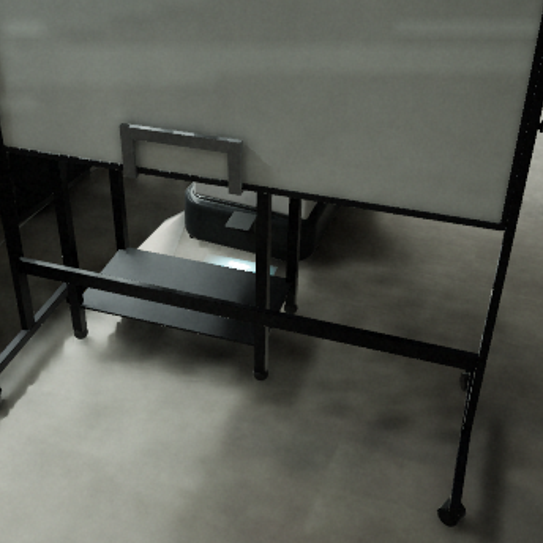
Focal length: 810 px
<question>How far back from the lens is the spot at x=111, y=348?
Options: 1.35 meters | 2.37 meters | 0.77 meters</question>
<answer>2.37 meters</answer>
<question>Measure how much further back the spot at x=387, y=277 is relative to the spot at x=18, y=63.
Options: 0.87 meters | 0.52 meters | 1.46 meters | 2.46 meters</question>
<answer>0.87 meters</answer>
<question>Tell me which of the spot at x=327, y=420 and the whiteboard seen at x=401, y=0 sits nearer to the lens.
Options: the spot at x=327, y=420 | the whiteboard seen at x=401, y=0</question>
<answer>the whiteboard seen at x=401, y=0</answer>
